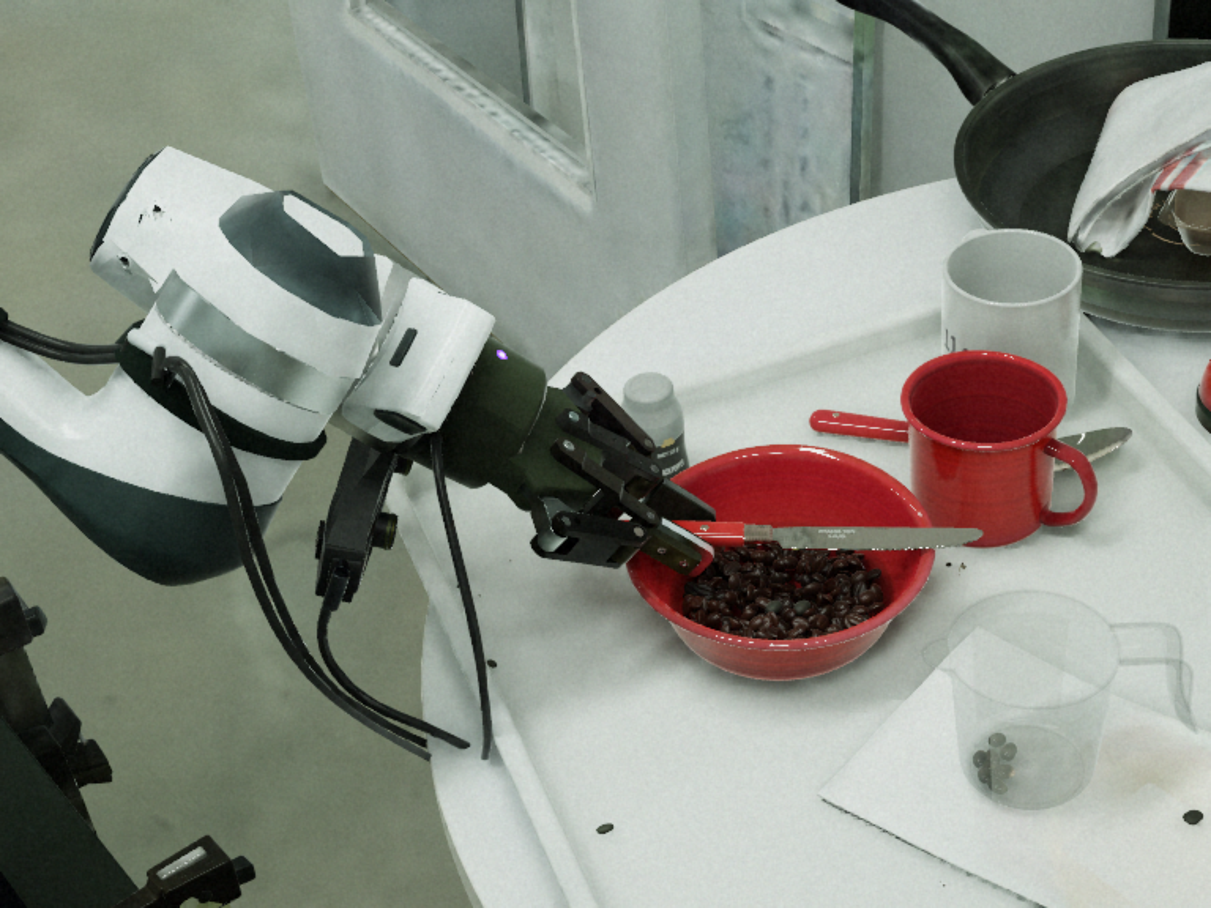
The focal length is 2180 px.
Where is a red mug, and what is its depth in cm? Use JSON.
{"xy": [956, 446], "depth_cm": 117.5}
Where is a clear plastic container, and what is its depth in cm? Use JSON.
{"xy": [1038, 678], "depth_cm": 109.7}
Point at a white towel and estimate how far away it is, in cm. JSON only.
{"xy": [1120, 194], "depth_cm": 141.4}
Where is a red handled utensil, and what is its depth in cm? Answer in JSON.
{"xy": [858, 421], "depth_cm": 130.8}
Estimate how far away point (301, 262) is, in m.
0.959
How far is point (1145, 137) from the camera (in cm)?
145.3
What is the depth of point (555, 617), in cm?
121.4
